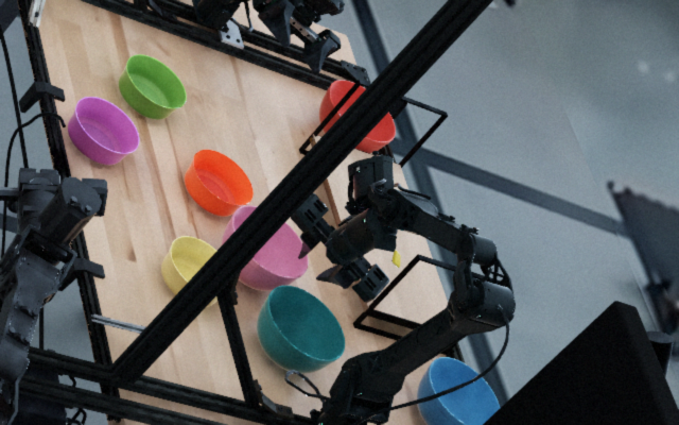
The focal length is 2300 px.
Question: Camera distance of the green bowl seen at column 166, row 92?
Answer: 384 cm

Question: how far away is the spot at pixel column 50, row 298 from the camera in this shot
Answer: 298 cm

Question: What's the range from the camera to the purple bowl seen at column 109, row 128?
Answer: 367 cm

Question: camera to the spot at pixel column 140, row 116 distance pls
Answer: 377 cm

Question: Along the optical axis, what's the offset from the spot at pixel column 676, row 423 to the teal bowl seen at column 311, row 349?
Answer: 83 cm

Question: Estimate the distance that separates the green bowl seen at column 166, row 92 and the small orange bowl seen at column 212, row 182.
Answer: 18 cm

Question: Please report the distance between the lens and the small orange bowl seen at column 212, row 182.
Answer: 377 cm

